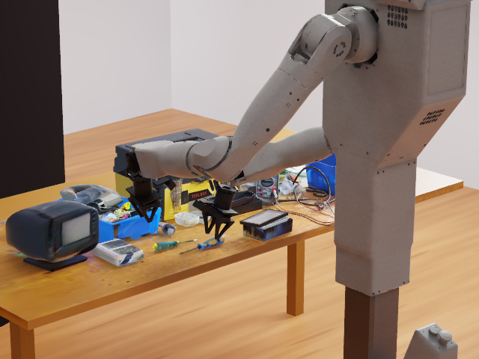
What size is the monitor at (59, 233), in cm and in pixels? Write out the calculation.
True span ≈ 26.8 cm
Opposite edges: (13, 247), (98, 223)
Span in pixels = √((98 - 13)² + (247 - 223)²) = 88 px
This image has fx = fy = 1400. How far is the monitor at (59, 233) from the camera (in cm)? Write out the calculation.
Depth = focal length × true span / span in pixels = 1400 × 26.8 / 88 = 426.4 cm
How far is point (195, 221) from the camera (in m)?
4.626
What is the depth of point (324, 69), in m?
3.753
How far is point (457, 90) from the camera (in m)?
3.814
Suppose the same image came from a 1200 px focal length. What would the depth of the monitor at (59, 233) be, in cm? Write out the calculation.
Depth = focal length × true span / span in pixels = 1200 × 26.8 / 88 = 365.5 cm
